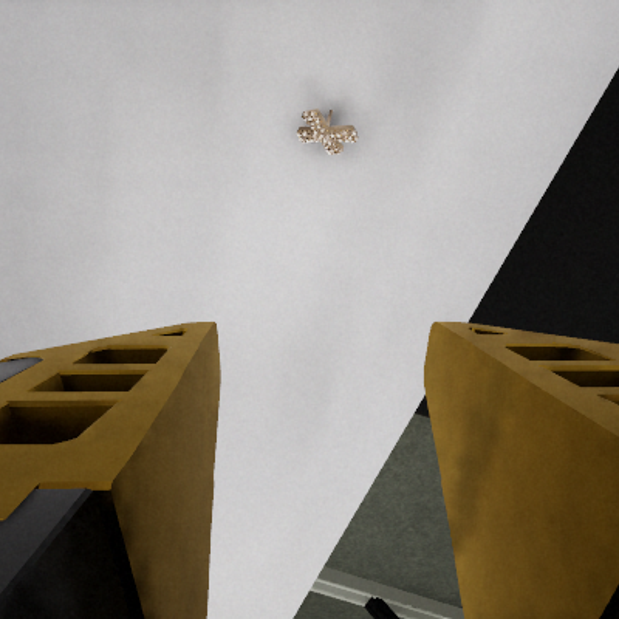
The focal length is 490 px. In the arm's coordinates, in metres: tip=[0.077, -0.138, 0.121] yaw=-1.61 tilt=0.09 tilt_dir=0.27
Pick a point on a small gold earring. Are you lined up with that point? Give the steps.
Small gold earring: pixel (335, 140)
Going straight down, the gripper lands at: (314, 238)
Gap right in the image ≈ 0.005 m
Gap up in the image ≈ 0.030 m
Image right, in the arm's axes = (cos(yaw), sin(yaw)) = (cos(-1.61), sin(-1.61)) = (-0.039, -0.999)
Image up, in the arm's axes = (-sin(yaw), cos(yaw)) = (0.999, -0.039)
Move = gap right × image right + gap up × image up = 0.005 × (-0.039, -0.999) + 0.030 × (0.999, -0.039) = (0.030, -0.006) m
Goal = tip + move = (0.077, -0.138) + (0.030, -0.006) = (0.107, -0.144) m
Length of the move = √(0.030² + (-0.006)²) = 0.031 m
Lined up (within 0.02 m)? 0.031 ≥ 0.02, so no
